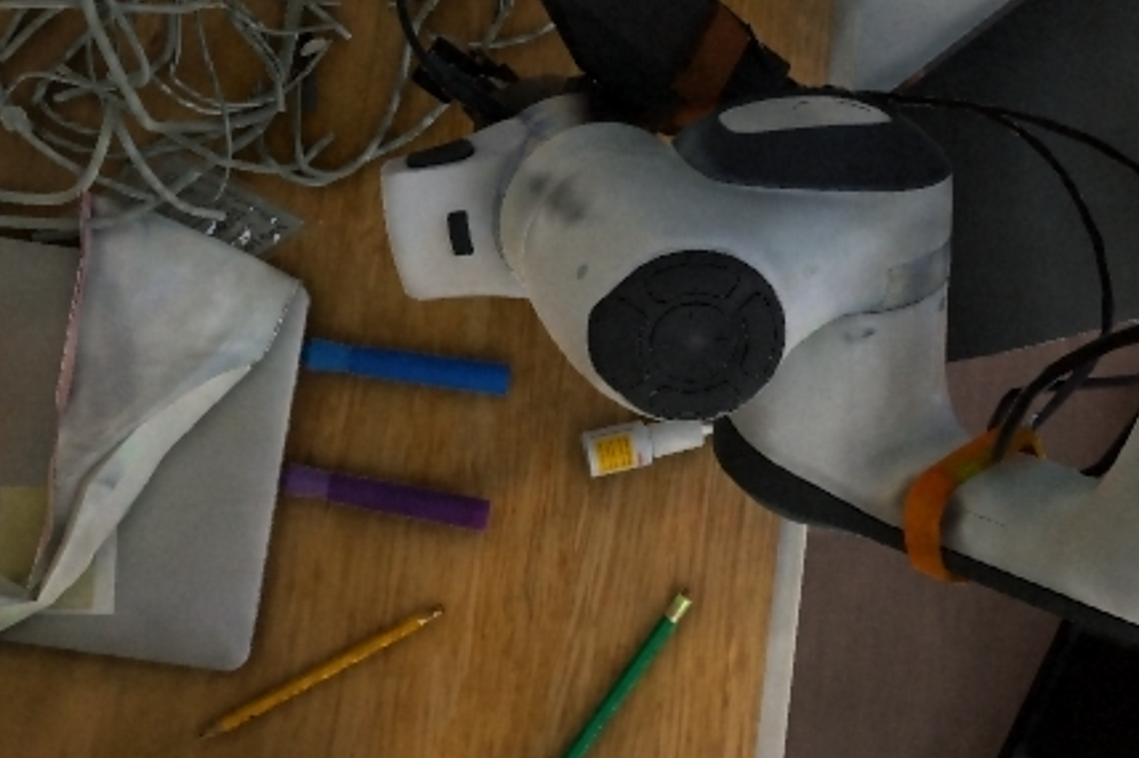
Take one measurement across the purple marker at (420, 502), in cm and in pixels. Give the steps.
Actual size ≈ 9.3 cm
Edge pixels: (327, 485), (489, 516)
Size in the image = √((489 − 327)² + (516 − 485)²) = 165 px
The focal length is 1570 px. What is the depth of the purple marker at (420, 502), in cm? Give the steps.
Distance = focal length × actual size ÷ size in the image = 1570 × 9.3 ÷ 165 = 88.5 cm
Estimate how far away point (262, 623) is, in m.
0.89
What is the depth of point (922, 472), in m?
0.62
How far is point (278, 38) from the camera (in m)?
0.94
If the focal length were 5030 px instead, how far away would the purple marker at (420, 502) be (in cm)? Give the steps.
Distance = focal length × actual size ÷ size in the image = 5030 × 9.3 ÷ 165 = 283.5 cm
